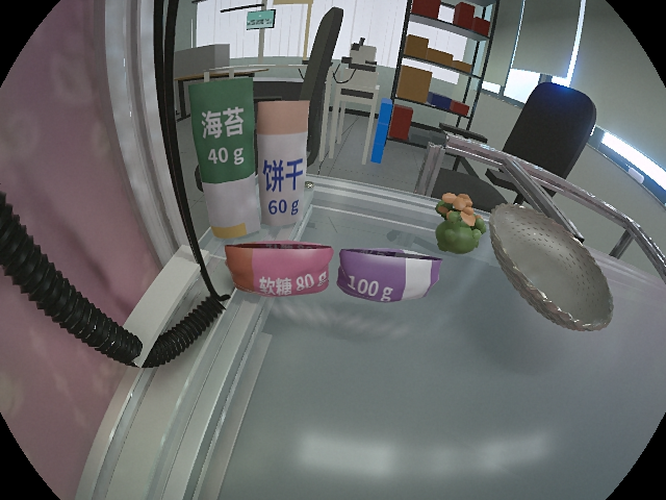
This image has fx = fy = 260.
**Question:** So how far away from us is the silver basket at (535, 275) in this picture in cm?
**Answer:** ~18.2 cm

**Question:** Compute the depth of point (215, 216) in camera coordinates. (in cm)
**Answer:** ~16.5 cm

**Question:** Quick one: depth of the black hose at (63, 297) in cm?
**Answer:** ~4.0 cm

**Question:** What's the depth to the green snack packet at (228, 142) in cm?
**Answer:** ~13.3 cm

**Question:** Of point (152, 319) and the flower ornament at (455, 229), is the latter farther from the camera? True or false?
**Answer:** true

